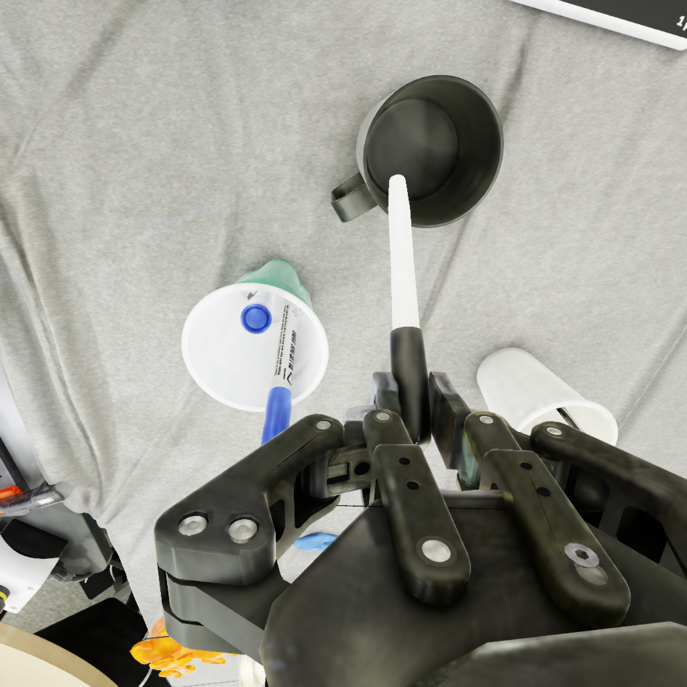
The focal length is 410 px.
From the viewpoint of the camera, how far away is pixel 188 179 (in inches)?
13.35

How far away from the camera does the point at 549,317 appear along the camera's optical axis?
41.0cm

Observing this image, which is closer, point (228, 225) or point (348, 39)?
point (348, 39)

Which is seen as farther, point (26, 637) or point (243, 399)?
point (26, 637)

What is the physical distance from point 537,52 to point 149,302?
0.379 metres

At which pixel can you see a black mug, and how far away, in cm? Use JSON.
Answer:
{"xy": [435, 162], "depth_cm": 31.0}

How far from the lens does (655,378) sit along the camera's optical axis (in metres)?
0.447

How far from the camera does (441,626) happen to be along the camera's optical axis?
65 mm

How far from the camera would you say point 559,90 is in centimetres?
31.9

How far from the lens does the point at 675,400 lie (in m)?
0.463

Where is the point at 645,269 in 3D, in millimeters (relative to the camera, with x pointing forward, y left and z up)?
(390, -285, 70)

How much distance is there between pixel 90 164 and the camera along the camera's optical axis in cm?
32.9

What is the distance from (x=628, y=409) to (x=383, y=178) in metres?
0.375

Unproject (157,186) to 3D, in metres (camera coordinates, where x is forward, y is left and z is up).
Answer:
(0.341, 0.153, 0.130)

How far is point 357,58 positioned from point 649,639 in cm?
35.8

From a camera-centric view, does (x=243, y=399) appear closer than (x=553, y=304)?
Yes

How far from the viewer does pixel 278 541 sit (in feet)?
0.340

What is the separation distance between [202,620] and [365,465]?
5.7 centimetres

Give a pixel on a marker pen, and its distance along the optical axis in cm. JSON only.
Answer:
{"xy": [284, 348], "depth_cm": 32.0}
